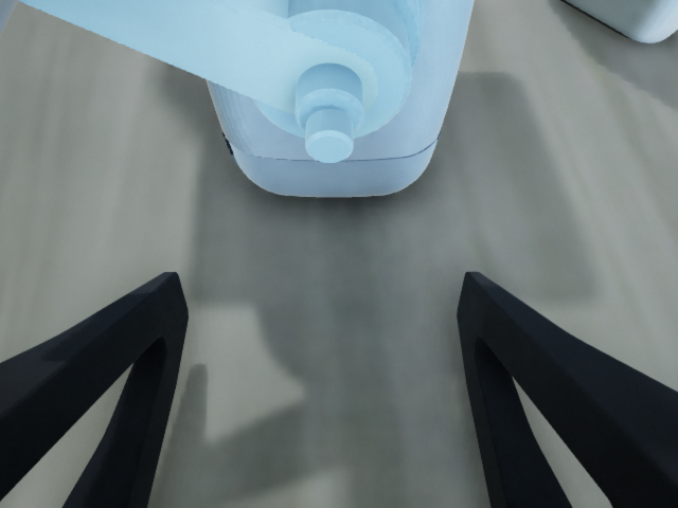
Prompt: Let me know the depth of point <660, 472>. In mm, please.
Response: 44 mm

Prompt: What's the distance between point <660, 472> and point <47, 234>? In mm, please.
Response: 152 mm

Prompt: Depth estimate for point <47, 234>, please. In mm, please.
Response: 137 mm

